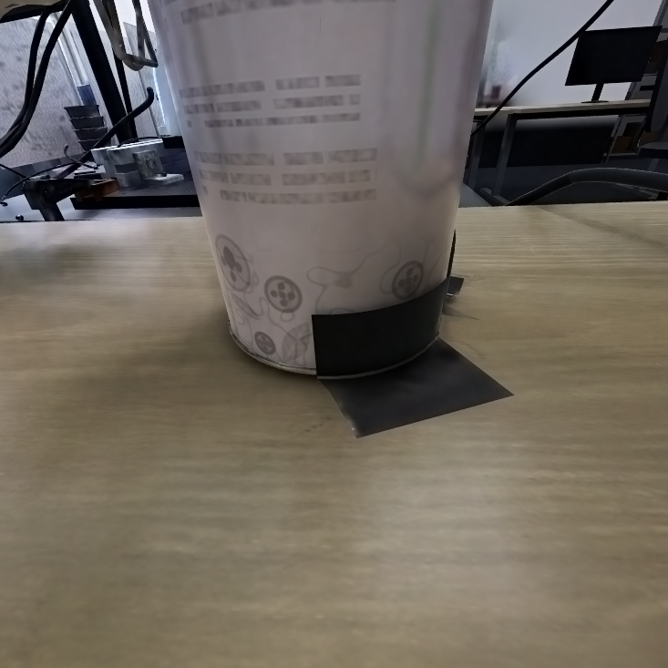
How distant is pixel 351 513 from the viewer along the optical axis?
0.073 meters

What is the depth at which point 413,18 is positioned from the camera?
6.2 centimetres

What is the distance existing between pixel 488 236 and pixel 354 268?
16.3cm

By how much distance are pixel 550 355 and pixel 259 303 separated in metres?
0.100

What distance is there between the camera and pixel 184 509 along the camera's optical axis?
0.075 meters

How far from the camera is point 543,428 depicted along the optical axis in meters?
0.090

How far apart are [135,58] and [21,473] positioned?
115 mm

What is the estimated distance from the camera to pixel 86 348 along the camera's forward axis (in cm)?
12.8

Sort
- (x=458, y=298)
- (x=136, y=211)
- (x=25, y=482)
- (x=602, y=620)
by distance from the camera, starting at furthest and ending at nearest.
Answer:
(x=136, y=211)
(x=458, y=298)
(x=25, y=482)
(x=602, y=620)

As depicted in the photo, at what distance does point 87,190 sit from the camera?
0.368 meters

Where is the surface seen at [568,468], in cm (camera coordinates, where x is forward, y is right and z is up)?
(8.0, 5.6, -3.2)

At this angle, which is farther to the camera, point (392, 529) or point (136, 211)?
point (136, 211)

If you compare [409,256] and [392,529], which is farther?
[409,256]

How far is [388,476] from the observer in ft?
0.263

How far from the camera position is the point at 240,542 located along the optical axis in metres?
0.069

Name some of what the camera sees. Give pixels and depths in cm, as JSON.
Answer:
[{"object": "black cable", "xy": [662, 182], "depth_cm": 18.7}, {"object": "black tape", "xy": [400, 385], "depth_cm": 10.5}]

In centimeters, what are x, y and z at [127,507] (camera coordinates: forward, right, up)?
(7.6, -4.8, -4.0)

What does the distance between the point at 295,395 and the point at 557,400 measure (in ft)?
0.255
